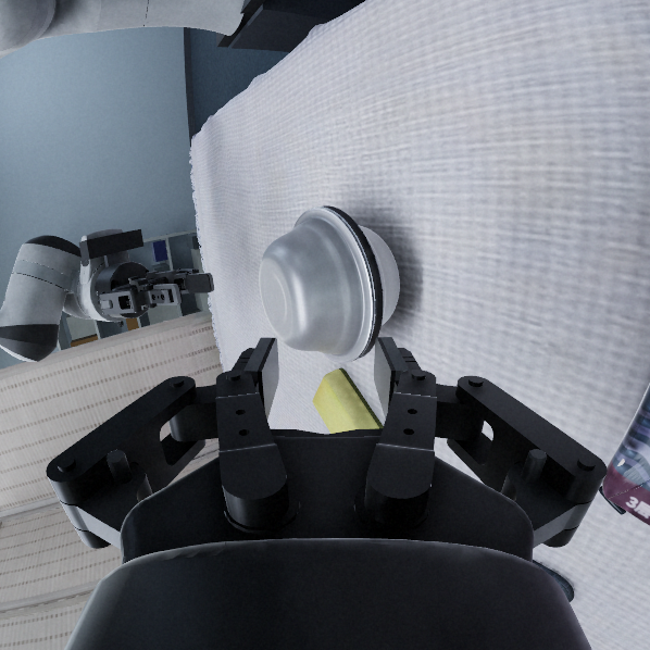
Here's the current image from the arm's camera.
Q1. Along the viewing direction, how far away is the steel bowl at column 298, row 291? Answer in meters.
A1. 0.249 meters.

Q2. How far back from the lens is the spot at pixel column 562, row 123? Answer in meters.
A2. 0.143 meters.

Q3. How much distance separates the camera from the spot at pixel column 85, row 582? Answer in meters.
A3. 0.578 meters.

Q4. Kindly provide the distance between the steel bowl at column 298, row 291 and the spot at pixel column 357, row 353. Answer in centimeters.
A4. 7.0 centimeters.

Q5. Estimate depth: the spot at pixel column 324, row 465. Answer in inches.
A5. 3.0 inches.

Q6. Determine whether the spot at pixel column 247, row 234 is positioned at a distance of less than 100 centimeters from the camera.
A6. Yes.

